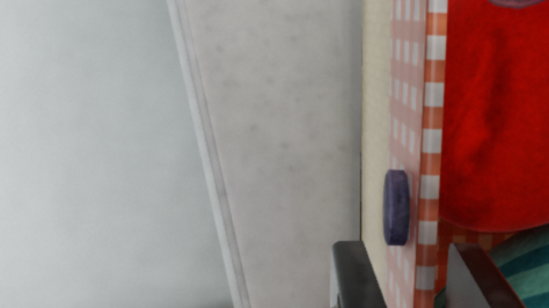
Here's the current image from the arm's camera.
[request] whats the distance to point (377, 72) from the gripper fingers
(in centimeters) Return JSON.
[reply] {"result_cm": 8.6}
